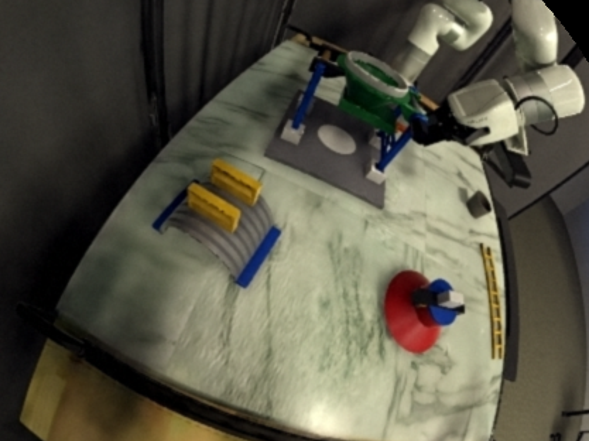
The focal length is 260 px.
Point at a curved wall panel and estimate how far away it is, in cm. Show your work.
Position in the image: (212, 209)
Edge pixels: (205, 247), (251, 178)
Span in the image = sqrt((251 - 205)^2 + (247 - 178)^2) = 83 px
Physical span: about 8.3 cm
Distance = focal length * physical span / span in the image = 260 * 8.3 / 83 = 26.0 cm
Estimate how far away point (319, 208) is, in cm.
36.7
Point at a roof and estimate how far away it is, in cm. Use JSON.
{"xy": [410, 328], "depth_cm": 29.9}
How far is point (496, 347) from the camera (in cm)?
35.3
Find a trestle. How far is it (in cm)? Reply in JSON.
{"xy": [391, 151], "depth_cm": 34.6}
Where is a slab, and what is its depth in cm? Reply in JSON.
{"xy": [329, 133], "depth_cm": 42.5}
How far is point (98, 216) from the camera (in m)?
0.458
